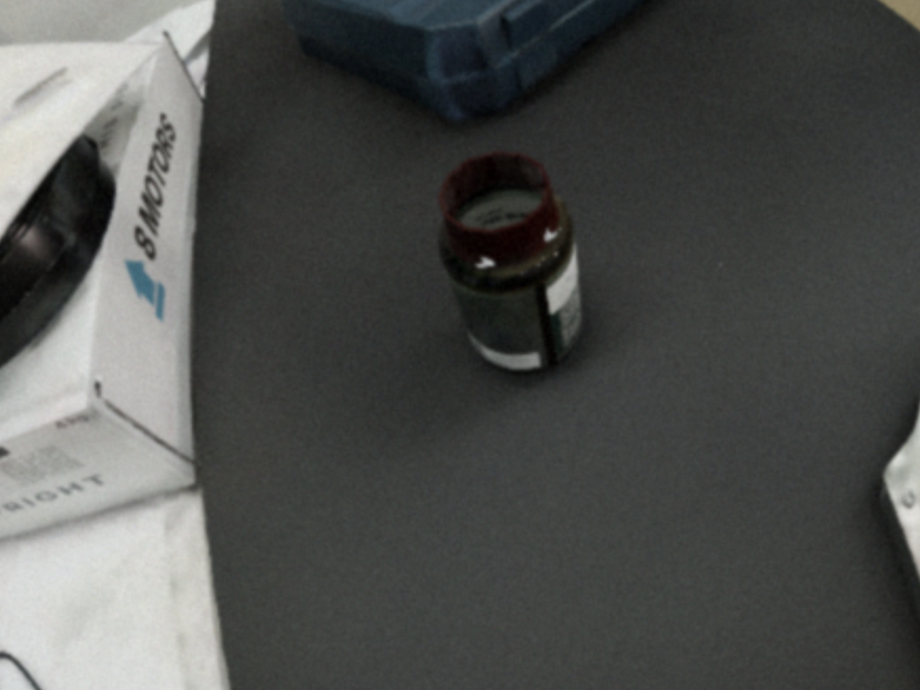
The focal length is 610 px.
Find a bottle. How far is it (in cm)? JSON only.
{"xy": [490, 266], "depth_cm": 25.8}
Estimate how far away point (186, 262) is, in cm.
46.6
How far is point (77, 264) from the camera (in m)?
0.318
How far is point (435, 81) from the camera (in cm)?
42.4
